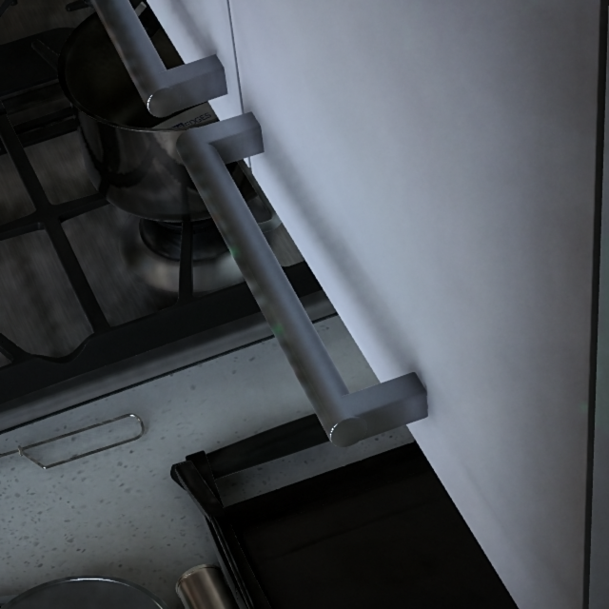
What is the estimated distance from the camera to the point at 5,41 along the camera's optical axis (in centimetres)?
183.2

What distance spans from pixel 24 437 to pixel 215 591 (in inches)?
8.81

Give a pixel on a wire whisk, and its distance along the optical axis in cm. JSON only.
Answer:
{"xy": [20, 448], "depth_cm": 144.2}

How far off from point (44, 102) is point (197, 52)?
33.80 inches

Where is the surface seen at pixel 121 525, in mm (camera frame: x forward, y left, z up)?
(1399, 126, -152)

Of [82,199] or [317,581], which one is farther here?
[82,199]

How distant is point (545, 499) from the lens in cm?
64.3

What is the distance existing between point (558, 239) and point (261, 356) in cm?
95.3

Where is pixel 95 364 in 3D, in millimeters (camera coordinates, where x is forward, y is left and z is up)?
(1467, 151, -44)

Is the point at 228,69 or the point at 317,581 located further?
the point at 317,581

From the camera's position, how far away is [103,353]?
1.47m

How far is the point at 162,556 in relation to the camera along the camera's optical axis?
137.8 cm

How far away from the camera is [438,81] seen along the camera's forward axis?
604 mm

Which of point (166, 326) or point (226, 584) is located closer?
point (226, 584)

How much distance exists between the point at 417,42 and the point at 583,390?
0.12 meters

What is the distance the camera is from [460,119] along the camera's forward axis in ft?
1.96

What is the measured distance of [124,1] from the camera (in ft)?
2.98

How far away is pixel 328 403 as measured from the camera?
73.2 centimetres
